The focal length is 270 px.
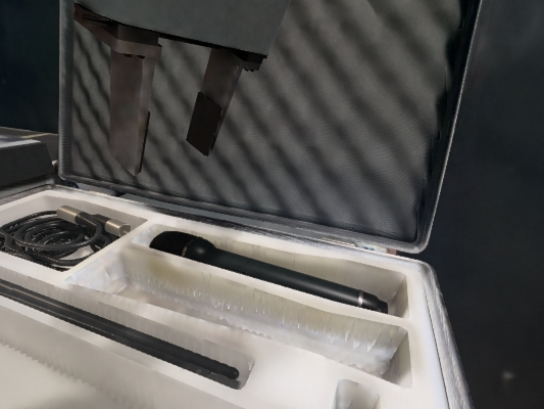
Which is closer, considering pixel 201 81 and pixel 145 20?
pixel 145 20

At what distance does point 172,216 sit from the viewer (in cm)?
34.2

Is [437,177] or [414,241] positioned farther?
[414,241]

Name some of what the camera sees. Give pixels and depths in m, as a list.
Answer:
- thin black rod (34, 300): 0.224 m

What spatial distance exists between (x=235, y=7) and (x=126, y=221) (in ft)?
0.914

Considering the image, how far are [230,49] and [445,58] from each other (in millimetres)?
202

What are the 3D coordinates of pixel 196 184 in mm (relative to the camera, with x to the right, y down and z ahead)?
(-99, -26, 357)

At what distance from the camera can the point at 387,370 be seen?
7.93 inches

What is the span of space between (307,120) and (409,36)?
0.122 meters

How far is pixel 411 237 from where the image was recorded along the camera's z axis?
0.911 feet

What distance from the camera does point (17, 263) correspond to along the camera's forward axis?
248 mm

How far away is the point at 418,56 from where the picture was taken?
26.1 cm

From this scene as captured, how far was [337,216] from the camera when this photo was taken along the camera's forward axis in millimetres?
299

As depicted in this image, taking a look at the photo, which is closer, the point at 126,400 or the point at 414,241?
the point at 126,400

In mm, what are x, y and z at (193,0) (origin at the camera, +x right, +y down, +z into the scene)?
(-42, -110, 150)

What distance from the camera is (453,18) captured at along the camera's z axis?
0.823ft

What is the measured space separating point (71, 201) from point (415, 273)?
43.6 centimetres

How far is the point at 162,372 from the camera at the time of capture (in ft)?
0.520
